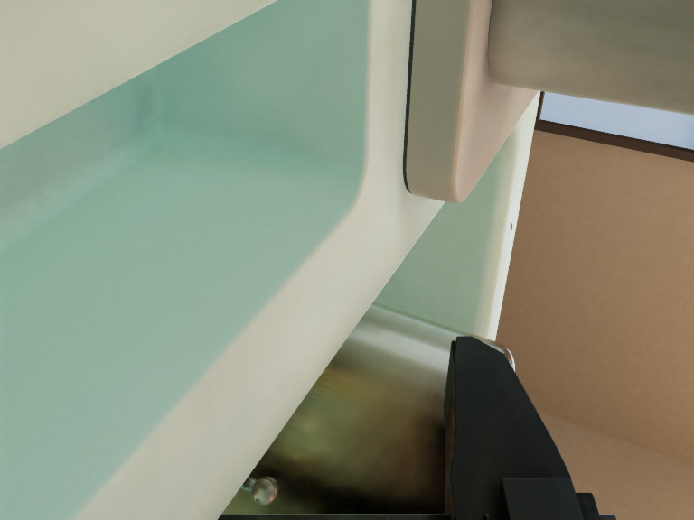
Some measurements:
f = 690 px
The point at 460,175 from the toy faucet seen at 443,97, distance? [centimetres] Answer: 1.5cm
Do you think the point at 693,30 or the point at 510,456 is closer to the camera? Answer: The point at 693,30
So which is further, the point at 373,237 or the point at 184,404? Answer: The point at 373,237
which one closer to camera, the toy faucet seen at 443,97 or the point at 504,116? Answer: The toy faucet seen at 443,97
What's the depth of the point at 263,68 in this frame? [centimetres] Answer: 9.8cm
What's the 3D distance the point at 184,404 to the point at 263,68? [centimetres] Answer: 5.0cm
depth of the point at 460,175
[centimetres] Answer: 11.5cm
